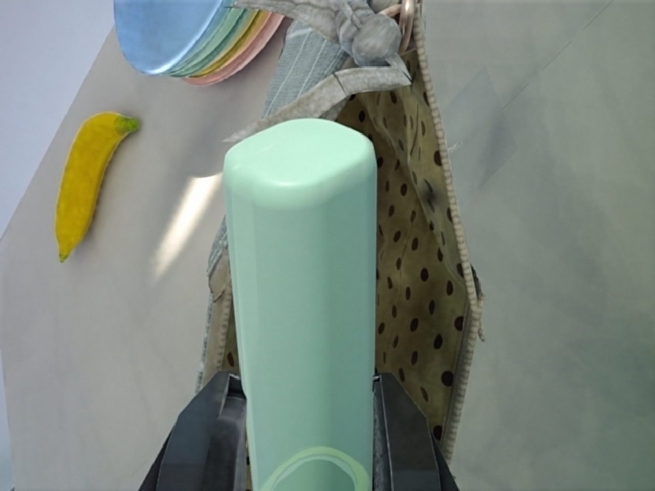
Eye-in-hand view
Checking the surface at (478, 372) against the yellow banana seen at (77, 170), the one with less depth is the surface at (478, 372).
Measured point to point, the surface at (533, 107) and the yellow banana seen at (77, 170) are 46.9cm apart.
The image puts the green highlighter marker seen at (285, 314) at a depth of 11.4cm.
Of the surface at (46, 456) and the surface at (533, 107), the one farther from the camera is the surface at (46, 456).
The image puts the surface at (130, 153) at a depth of 67.0cm.
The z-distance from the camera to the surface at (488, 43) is 36.7cm.
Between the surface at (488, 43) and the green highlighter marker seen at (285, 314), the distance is 28.6cm.
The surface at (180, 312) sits 57.0cm from the camera.
